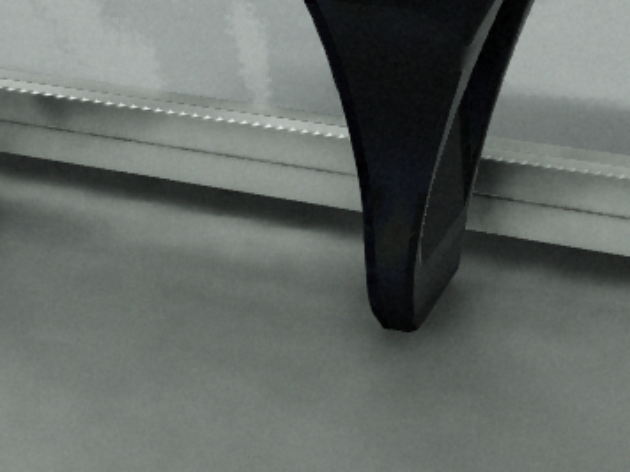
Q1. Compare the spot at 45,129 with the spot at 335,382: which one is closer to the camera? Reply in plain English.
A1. Checking the spot at 45,129 against the spot at 335,382, the one with less depth is the spot at 335,382.

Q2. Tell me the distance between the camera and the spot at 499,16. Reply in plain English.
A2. Judging by eye, the spot at 499,16 is 254 mm from the camera.

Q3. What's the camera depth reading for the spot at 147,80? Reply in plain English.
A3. The distance between the lens and the spot at 147,80 is 334 mm.

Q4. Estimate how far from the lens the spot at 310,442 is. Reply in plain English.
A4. Looking through the camera, the spot at 310,442 is about 237 mm away.

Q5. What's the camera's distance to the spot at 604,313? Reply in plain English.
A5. From where the picture was taken, the spot at 604,313 is about 270 mm away.

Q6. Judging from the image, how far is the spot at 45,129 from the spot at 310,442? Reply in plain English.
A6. The distance of the spot at 45,129 from the spot at 310,442 is about 110 mm.

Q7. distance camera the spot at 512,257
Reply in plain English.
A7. The spot at 512,257 has a depth from the camera of 289 mm.

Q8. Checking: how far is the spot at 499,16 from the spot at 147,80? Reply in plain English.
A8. Straight-line distance, the spot at 499,16 to the spot at 147,80: 101 mm.

